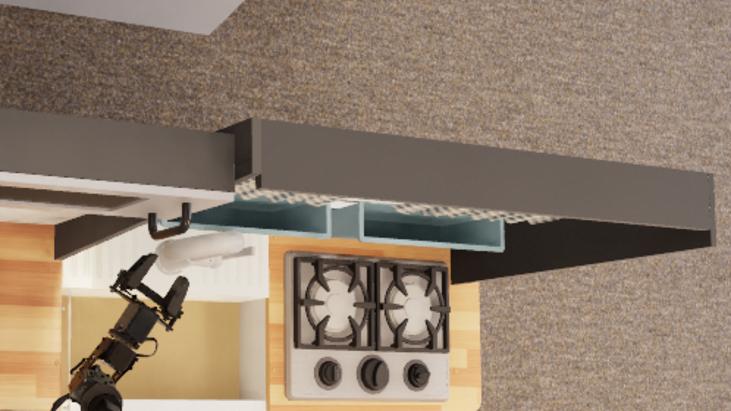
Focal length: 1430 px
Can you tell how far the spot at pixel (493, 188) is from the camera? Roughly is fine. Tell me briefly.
Depth: 1.6 meters.
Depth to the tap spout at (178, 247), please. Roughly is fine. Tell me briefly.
About 1.7 meters.
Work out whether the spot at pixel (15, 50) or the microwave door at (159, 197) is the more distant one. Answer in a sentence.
My answer is the spot at pixel (15, 50).
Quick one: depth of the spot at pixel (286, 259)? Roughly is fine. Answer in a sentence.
I'd estimate 2.0 meters.
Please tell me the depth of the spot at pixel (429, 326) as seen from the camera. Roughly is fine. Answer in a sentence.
I'd say 2.1 meters.
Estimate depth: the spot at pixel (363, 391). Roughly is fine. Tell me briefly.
About 2.1 meters from the camera.
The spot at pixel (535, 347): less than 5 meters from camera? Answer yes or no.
Yes.
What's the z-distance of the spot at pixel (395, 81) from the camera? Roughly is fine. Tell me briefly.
2.9 meters, roughly.
